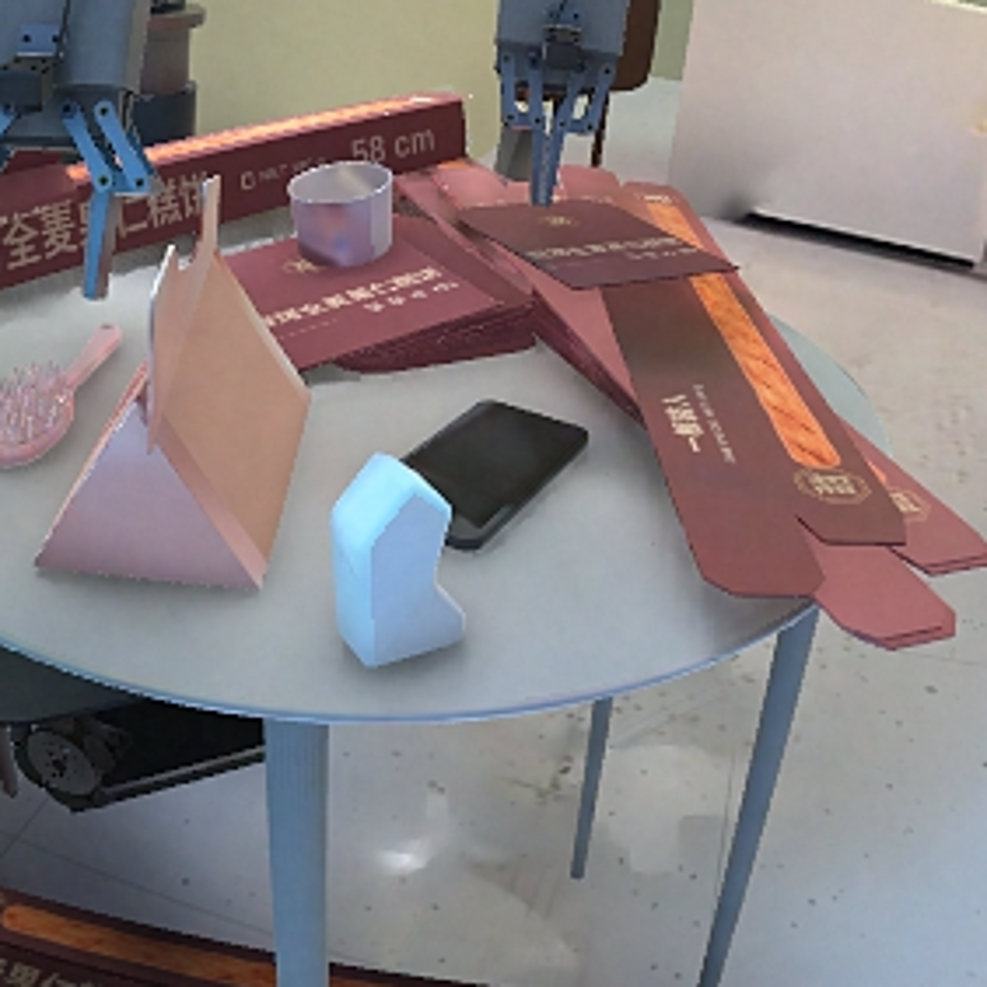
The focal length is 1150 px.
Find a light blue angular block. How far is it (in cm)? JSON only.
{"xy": [404, 589], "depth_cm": 43.4}
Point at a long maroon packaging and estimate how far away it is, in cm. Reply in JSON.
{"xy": [740, 530], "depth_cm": 51.7}
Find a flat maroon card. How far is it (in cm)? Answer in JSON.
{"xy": [554, 232], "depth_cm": 90.9}
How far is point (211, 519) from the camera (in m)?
0.463
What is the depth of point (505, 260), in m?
0.860
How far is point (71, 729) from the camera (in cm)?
111.8
